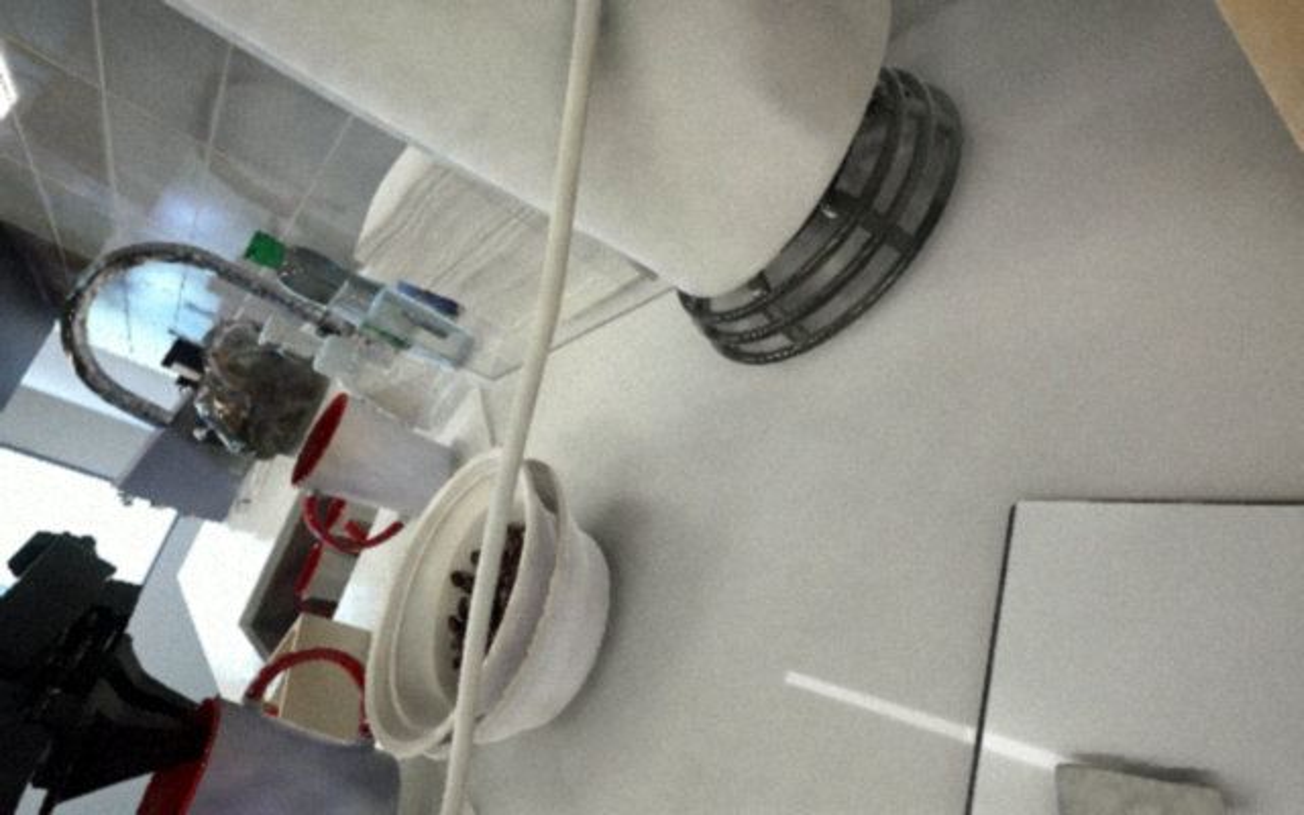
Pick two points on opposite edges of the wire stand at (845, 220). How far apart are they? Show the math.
Physical size ≈ 15.8 cm
Opposite edges: (723, 354), (954, 102)
Size in pixels = √((954 - 723)² + (354 - 102)²) = 342 px
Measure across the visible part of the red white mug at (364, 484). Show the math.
Physical size ≈ 11.7 cm
Opposite edges: (332, 547), (397, 421)
Size in pixels = √((397 - 332)² + (547 - 421)²) = 142 px
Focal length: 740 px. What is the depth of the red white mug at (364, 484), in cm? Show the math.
Distance from the camera = focal length · physical size / size in pixels = 740 · 11.7 / 142 = 61.0 cm
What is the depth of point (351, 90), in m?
0.280
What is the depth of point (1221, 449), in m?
0.193
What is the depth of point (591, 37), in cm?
24.0
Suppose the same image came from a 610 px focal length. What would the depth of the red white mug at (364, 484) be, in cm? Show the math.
Distance from the camera = focal length · physical size / size in pixels = 610 · 11.7 / 142 = 50.3 cm
